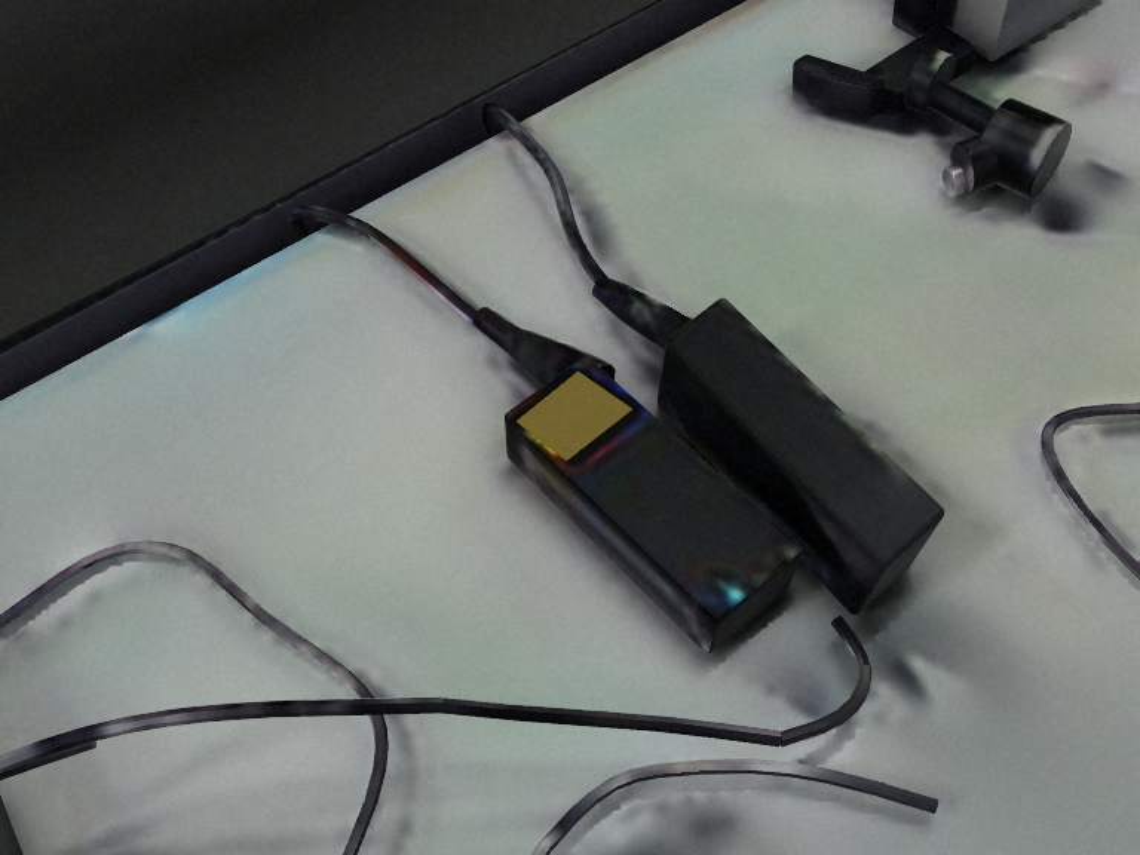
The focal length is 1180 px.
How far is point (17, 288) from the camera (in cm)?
50.8
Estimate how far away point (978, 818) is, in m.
0.366
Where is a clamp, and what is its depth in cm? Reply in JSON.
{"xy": [1023, 149], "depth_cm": 46.6}
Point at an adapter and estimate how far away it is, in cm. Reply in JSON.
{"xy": [817, 450], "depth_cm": 38.7}
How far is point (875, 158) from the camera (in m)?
0.509
